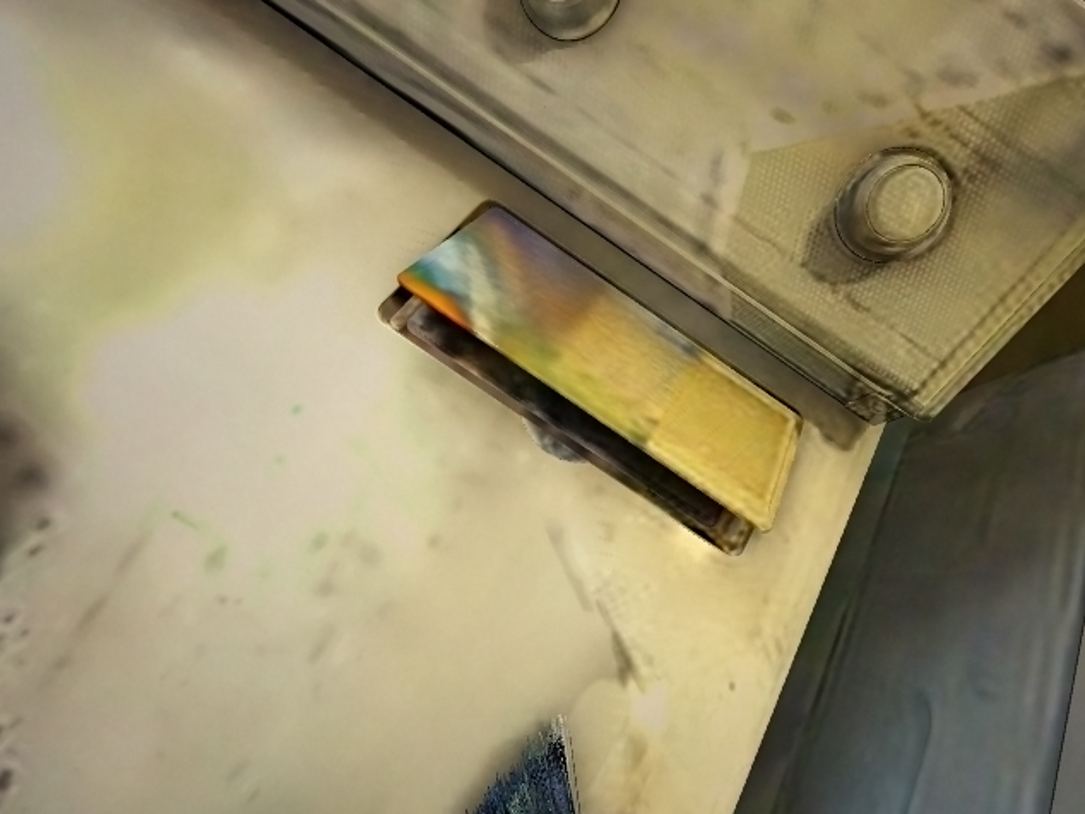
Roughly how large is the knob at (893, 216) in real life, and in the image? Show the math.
Actual span ≈ 4.9 cm
Edges: (893, 149), (893, 261)
Span in the image = 261 − 149 = 112 px
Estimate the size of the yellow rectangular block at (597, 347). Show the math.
Actual span ≈ 21.5 cm
Edges: (443, 241), (786, 477)
Span in the image = √((786 − 443)² + (477 − 241)²) = 416 px
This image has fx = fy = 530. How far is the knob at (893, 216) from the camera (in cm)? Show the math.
Distance = focal length × actual span / span in the image = 530 × 4.9 / 112 = 23.2 cm
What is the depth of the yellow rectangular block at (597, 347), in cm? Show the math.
Distance = focal length × actual span / span in the image = 530 × 21.5 / 416 = 27.4 cm
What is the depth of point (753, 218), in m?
0.258
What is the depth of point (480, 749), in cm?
21.8
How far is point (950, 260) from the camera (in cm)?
24.9
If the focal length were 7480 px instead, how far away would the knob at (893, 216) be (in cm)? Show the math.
Distance = focal length × actual span / span in the image = 7480 × 4.9 / 112 = 327.2 cm
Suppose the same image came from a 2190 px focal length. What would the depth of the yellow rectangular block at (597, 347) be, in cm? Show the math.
Distance = focal length × actual span / span in the image = 2190 × 21.5 / 416 = 113.2 cm
